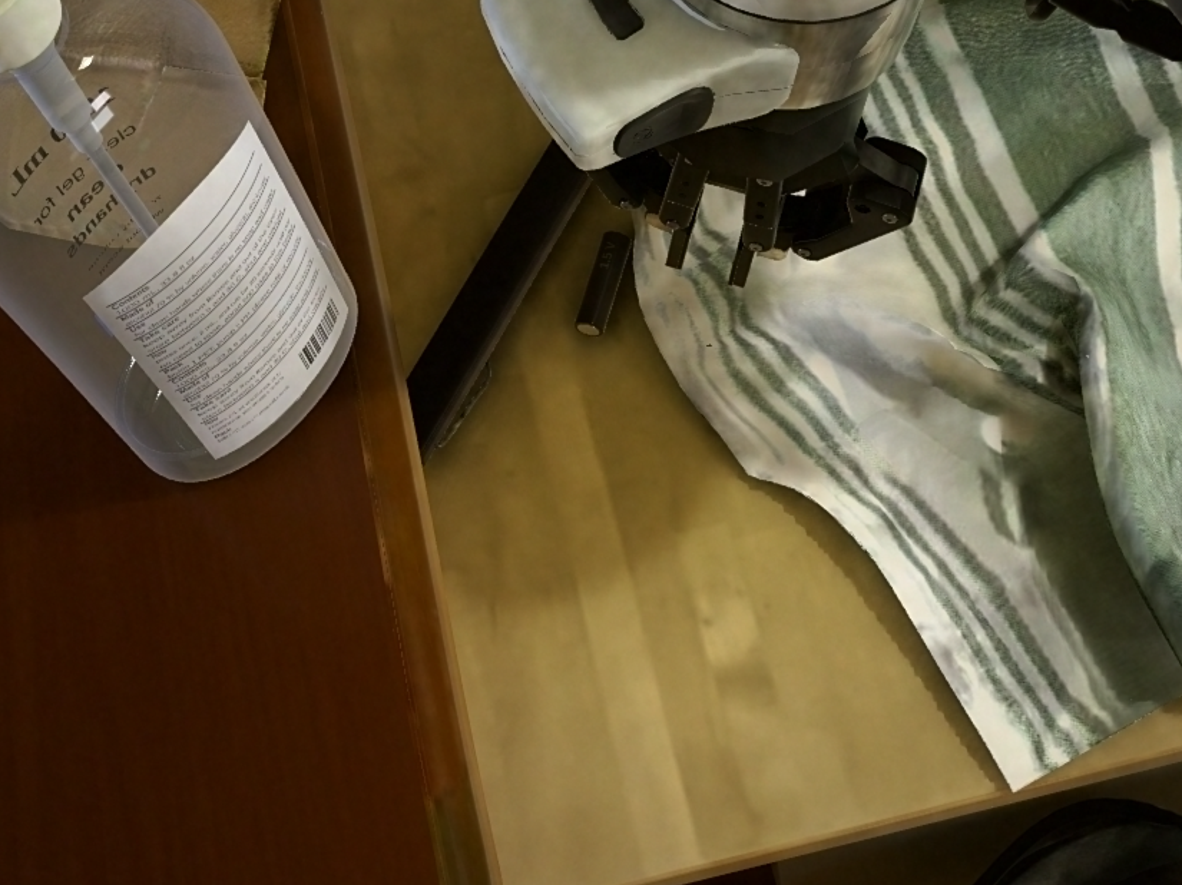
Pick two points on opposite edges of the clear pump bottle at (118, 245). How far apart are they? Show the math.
Real span ≈ 9.5 cm
Edge pixels: (18, 324), (270, 125)
Span in the image = √((270 - 18)² + (324 - 125)²) = 321 px
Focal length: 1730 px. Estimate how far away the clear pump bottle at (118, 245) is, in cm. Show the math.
Distance from the camera = focal length × real span / span in the image = 1730 × 9.5 / 321 = 51.2 cm
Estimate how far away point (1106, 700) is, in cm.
68.5
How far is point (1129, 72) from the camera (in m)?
0.797
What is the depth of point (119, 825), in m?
0.571
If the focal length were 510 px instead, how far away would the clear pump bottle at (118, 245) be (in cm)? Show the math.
Distance from the camera = focal length × real span / span in the image = 510 × 9.5 / 321 = 15.1 cm
